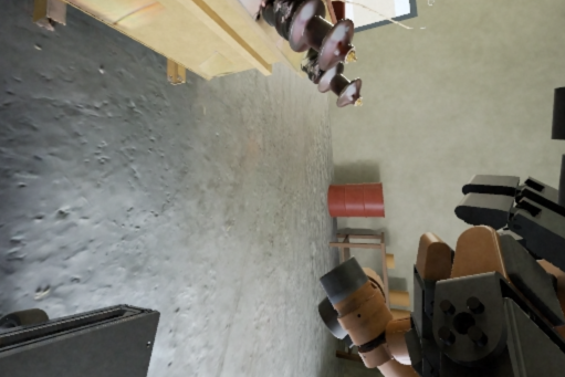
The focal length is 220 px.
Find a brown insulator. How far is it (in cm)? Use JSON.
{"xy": [305, 30], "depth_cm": 57.9}
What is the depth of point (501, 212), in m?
0.15
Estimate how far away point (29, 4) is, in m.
0.64
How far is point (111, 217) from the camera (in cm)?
78.7
